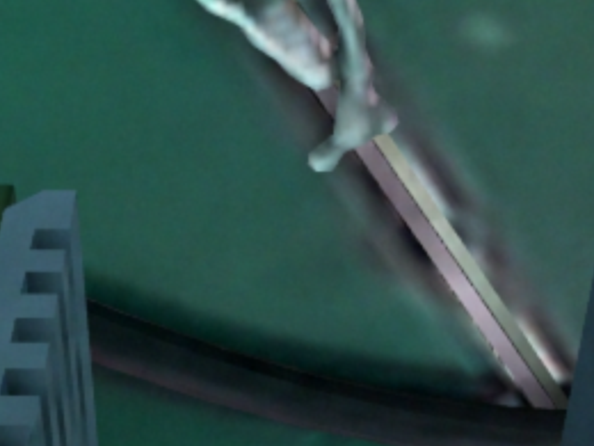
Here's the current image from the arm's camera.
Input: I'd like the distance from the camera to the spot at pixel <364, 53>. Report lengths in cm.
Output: 12cm
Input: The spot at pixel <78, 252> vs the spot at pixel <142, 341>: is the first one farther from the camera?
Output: nope
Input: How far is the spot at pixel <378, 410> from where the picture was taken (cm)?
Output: 15cm
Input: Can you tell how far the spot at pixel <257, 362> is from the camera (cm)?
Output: 14cm
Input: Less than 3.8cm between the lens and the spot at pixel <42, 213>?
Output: nope
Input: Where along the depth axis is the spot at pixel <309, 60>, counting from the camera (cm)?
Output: 12cm
